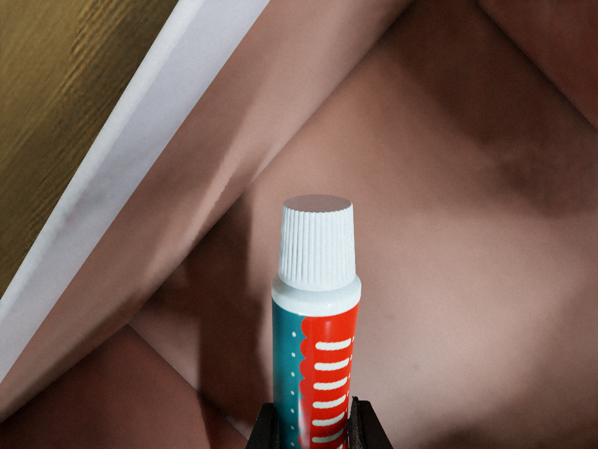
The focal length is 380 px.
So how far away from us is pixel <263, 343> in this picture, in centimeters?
Close to 16 centimeters.
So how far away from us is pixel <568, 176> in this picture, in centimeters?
Close to 11 centimeters.
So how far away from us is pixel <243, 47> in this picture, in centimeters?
Close to 5 centimeters.
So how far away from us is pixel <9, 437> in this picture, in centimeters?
Close to 12 centimeters.
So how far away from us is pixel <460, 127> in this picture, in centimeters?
Close to 11 centimeters.
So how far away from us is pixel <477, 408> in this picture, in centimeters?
Close to 14 centimeters.
